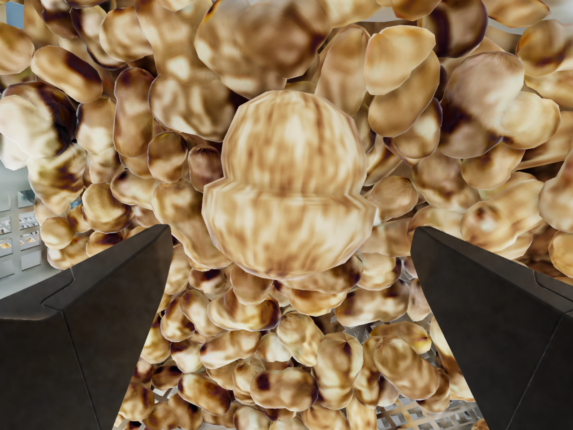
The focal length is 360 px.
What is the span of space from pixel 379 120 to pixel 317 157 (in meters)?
0.03

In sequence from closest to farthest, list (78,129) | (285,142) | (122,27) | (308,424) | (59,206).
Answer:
(285,142), (122,27), (78,129), (59,206), (308,424)

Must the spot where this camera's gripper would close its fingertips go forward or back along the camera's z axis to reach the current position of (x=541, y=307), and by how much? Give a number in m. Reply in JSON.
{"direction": "back", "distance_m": 0.046}

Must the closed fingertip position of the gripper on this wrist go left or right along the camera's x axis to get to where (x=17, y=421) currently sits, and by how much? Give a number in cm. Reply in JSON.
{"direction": "left", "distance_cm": 4.1}

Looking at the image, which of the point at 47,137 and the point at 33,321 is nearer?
the point at 33,321

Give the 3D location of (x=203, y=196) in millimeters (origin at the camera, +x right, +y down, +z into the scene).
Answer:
(-29, -6, 125)

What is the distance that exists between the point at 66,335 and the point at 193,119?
112mm

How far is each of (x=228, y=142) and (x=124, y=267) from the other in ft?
0.19

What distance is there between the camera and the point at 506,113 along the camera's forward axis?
136 millimetres

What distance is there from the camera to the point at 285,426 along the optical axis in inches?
9.04

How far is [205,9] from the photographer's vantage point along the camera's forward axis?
0.15m

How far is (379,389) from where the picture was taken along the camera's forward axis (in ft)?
0.74

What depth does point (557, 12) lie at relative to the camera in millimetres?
147

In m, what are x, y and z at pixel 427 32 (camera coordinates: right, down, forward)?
(0.042, -0.055, 0.109)

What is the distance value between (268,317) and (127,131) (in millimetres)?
123

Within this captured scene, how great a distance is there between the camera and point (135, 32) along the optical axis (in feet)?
0.51

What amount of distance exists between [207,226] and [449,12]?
11.1 cm

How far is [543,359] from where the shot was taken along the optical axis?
6.8 centimetres

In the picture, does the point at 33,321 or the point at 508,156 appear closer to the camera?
the point at 33,321

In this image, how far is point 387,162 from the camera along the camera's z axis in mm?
194

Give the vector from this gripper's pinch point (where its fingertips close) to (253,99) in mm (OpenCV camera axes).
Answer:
(-13, -48, 9)

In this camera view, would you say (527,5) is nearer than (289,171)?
No

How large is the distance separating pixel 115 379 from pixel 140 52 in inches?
5.76

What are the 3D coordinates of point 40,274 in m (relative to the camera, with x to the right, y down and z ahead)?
(-0.169, 0.041, 0.238)

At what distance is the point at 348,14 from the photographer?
12.6 centimetres

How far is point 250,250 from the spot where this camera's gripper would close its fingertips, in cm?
1.4

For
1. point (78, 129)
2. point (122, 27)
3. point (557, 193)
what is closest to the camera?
point (557, 193)
